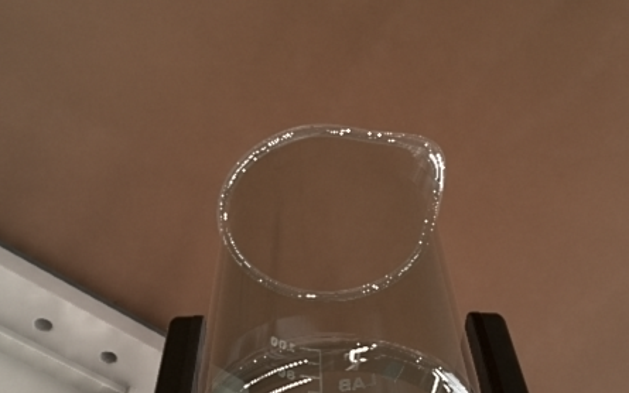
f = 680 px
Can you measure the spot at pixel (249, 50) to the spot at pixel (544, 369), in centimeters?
Roughly 18.0 centimeters.
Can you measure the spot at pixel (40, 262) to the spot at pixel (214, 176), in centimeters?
Roughly 7.3 centimeters.
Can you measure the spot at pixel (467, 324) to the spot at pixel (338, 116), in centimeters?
Roughly 9.8 centimeters.
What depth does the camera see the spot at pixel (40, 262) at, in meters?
Somewhere near 0.238 meters.
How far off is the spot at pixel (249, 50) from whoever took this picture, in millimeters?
Close to 195 millimeters.
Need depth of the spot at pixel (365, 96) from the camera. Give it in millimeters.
Looks like 205 millimeters.
